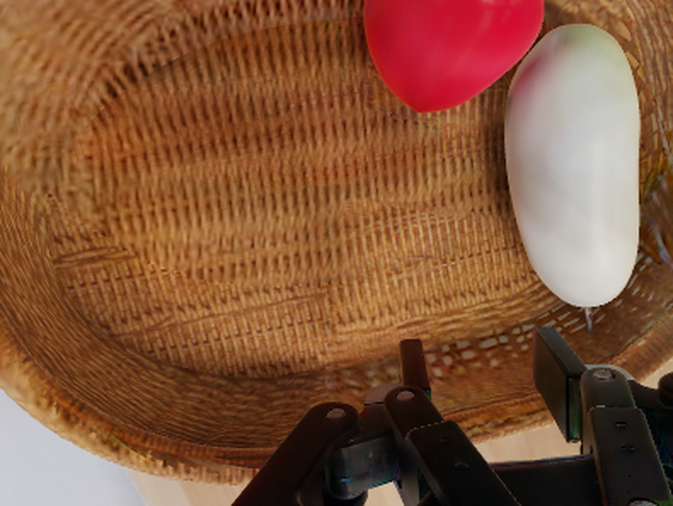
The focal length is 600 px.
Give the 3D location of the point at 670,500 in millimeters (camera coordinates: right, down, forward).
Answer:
(59, 44, 101)

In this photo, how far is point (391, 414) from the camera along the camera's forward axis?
5.95 inches

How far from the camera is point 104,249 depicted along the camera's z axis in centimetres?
28.8

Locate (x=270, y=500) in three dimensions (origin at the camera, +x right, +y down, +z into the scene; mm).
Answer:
(-13, 51, 123)

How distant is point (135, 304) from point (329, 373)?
0.104 metres

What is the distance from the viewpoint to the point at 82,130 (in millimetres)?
277

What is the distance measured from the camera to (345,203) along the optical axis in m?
0.301

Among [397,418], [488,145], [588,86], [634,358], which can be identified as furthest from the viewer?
[488,145]

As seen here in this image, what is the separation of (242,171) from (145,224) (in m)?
0.051

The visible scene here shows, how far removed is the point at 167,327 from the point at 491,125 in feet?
0.633

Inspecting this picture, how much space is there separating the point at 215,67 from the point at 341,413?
0.187 m

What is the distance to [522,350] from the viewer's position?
0.324 metres

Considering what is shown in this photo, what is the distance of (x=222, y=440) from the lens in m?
0.288

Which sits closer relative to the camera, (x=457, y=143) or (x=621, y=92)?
(x=621, y=92)

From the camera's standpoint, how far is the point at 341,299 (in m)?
0.312

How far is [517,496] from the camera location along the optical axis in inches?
4.61

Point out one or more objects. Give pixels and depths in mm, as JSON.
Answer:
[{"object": "red radish", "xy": [418, 21], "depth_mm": 234}, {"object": "white vegetable", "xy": [585, 155], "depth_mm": 254}]

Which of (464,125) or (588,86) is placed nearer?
(588,86)
